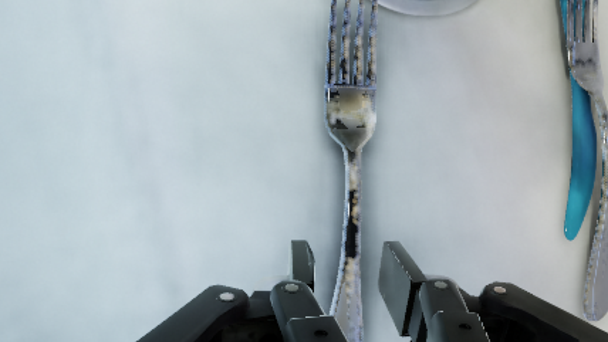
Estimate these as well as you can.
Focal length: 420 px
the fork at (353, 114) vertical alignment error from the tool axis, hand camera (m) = 0.055 up
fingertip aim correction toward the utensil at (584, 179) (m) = 0.148 to the right; 0.024 up
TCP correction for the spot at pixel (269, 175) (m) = 0.030 to the left; 0.026 up
